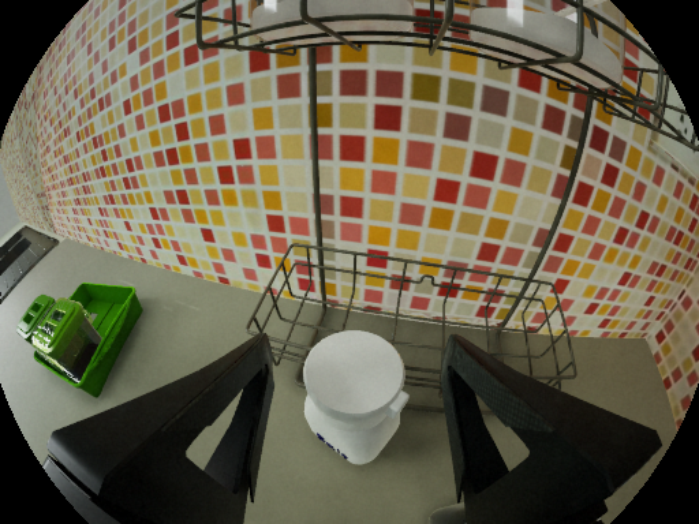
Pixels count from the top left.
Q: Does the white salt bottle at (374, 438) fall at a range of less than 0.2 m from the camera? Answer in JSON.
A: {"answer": true}
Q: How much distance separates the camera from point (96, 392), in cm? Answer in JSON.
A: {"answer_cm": 15.5}
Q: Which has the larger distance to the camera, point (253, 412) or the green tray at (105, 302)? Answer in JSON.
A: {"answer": "green tray at (105, 302)"}
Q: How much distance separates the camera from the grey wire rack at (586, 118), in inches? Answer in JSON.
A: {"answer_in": 4.1}
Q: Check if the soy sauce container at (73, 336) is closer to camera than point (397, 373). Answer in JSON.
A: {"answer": false}
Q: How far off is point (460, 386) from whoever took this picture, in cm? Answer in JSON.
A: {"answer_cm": 7.8}
